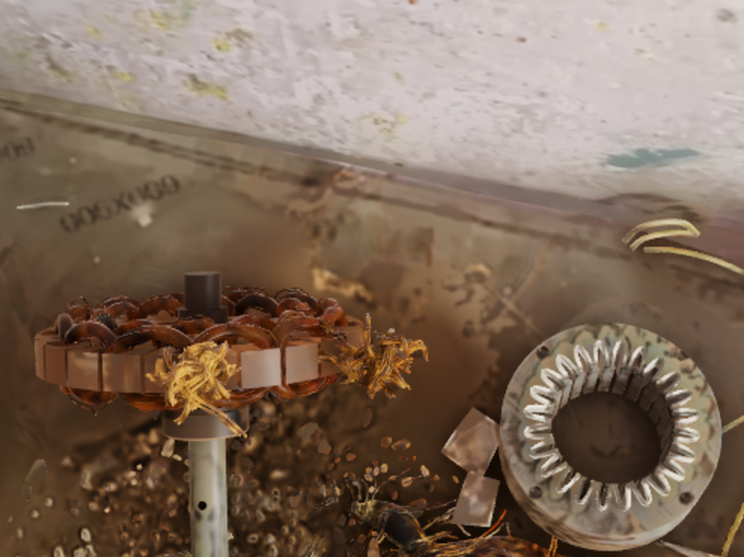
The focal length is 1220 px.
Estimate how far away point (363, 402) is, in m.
0.550
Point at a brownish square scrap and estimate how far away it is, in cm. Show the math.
Position in the image: (476, 429)
Endpoints: (460, 466), (490, 420)
Size in the image = sqrt((490 - 460)^2 + (466 - 420)^2) = 55 px
Physical size ≈ 2.5 cm
Depth = focal length * physical size / size in the image = 1220 * 2.5 / 55 = 55.5 cm
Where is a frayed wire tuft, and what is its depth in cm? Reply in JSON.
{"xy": [398, 350], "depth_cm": 45.0}
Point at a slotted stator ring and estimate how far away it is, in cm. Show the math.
Position in the image: (554, 505)
Endpoints: (609, 322), (609, 550)
Size in the image = 550 - 322 = 228 px
Physical size ≈ 9.7 cm
Depth = focal length * physical size / size in the image = 1220 * 9.7 / 228 = 51.9 cm
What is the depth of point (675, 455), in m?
0.506
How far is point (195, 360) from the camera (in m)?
0.418
